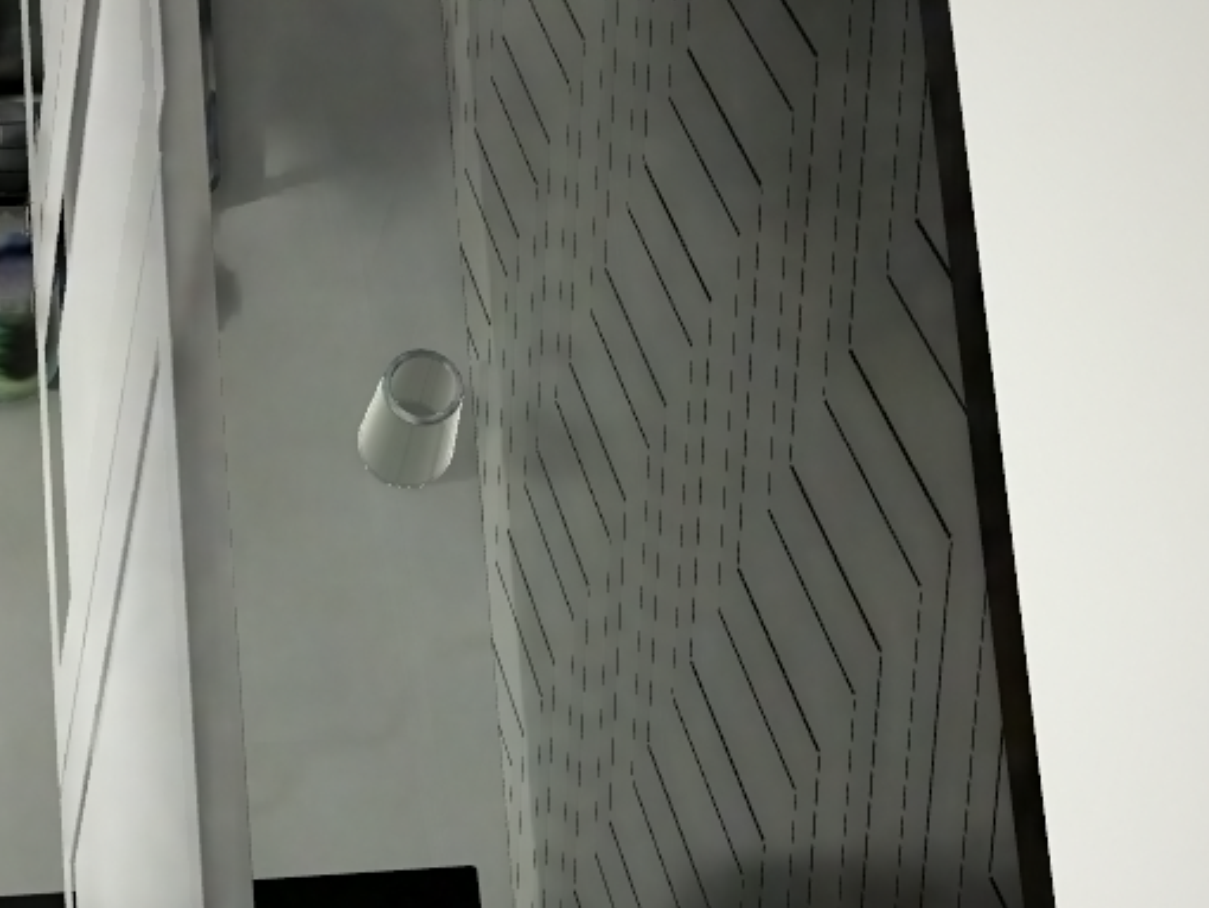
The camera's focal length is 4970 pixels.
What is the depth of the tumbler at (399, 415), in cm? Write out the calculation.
Physical size ≈ 6.3 cm
Edge pixels: (367, 409), (457, 427)
Size in the image = √((457 - 367)² + (427 - 409)²) = 92 px
Distance = focal length × physical size / size in the image = 4970 × 6.3 / 92 = 340.3 cm
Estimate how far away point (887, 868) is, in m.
2.250
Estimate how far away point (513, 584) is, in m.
3.347
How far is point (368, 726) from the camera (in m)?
3.416
